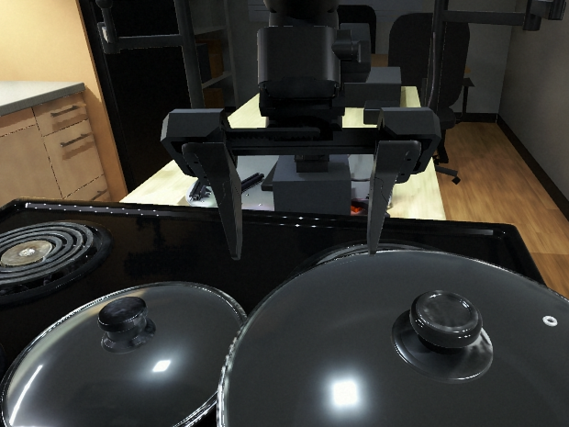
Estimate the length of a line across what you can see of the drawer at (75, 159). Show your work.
Actual size ≈ 27.3 cm
Opposite edges: (65, 127), (84, 185)
Apparent size = √((84 - 65)² + (185 - 127)²) = 61 px
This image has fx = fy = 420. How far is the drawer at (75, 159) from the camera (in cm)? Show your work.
Distance = focal length · actual size / apparent size = 420 · 27.3 / 61 = 188.0 cm
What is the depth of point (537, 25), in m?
0.835
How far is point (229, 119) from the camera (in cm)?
140.2
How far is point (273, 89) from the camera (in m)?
0.259
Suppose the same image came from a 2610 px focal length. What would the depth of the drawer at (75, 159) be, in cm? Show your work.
Distance = focal length · actual size / apparent size = 2610 · 27.3 / 61 = 1168.1 cm
